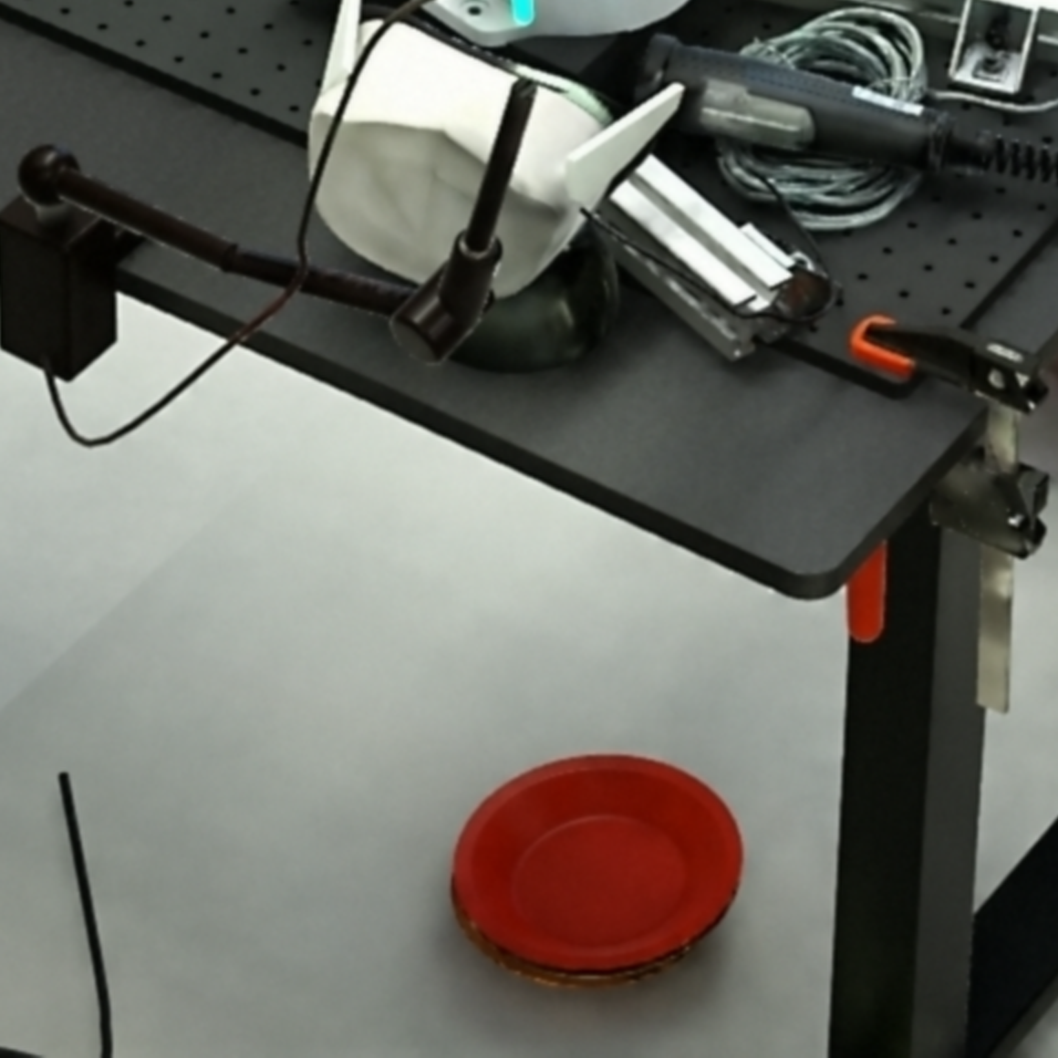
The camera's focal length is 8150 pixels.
Q1. How wide is the red plate located at (556, 857) from the gripper's point of view? A rough figure will do.
A1. Around 0.2 meters

Q2. How far is the grey cable located at (813, 40) from where the picture was taken? A rough figure will do.
A2. Around 4.4 meters

